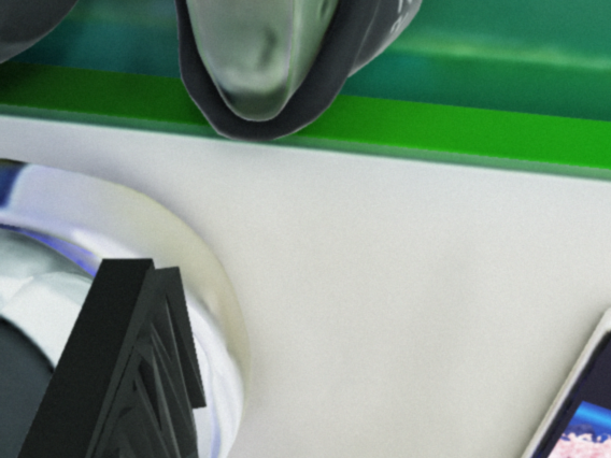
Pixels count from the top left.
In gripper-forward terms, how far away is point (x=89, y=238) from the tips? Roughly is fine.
10cm
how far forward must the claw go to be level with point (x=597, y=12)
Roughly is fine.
16cm
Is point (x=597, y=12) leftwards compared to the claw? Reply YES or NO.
NO
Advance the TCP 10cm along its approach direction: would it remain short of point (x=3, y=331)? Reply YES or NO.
NO
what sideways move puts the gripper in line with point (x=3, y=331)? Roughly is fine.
11cm to the left
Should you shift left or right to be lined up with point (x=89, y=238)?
Left
